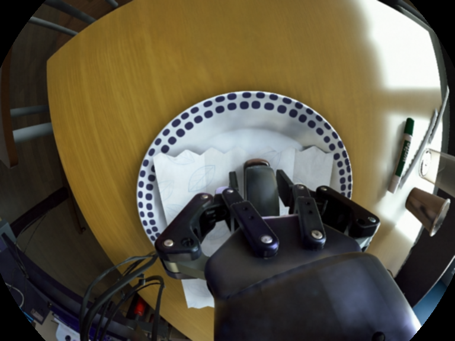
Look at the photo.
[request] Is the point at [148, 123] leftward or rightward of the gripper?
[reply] left
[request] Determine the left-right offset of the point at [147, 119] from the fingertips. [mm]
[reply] left: 113mm
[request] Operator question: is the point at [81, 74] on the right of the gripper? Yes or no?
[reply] no
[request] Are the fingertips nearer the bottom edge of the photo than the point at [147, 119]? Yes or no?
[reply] yes
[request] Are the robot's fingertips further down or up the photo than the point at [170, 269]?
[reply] up
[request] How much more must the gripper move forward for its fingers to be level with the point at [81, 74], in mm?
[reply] approx. 25mm
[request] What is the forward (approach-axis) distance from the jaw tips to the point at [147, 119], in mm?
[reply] approx. 18mm
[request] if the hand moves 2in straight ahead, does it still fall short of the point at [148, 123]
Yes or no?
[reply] no
